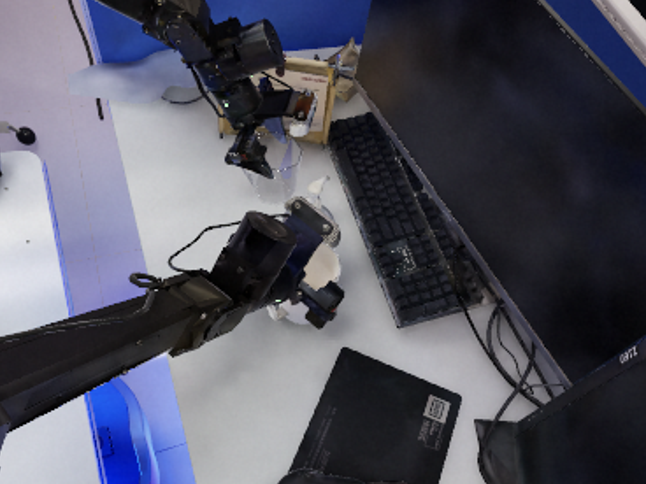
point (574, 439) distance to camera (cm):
64
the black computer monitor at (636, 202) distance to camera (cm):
54
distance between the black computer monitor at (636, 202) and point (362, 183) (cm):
53
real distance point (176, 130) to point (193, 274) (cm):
56
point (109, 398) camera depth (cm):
134
